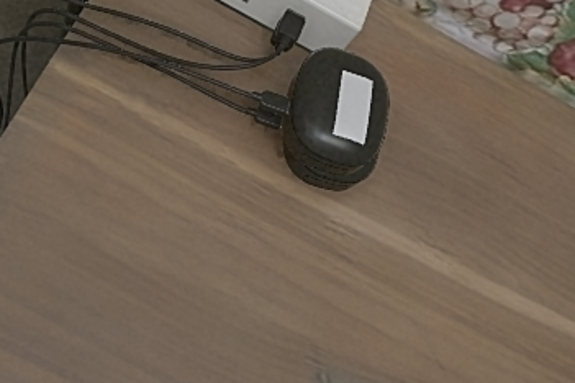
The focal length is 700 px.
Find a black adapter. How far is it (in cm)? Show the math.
Position in the image: (338, 82)
Opposite edges: (317, 170), (356, 54)
Span in pixels = sqrt((356 - 317)^2 + (170 - 54)^2) = 122 px
Physical span ≈ 7.3 cm
Distance = focal length * physical span / span in pixels = 700 * 7.3 / 122 = 41.9 cm
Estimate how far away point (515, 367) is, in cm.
44.0
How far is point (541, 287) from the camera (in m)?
0.471
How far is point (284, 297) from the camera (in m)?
0.399
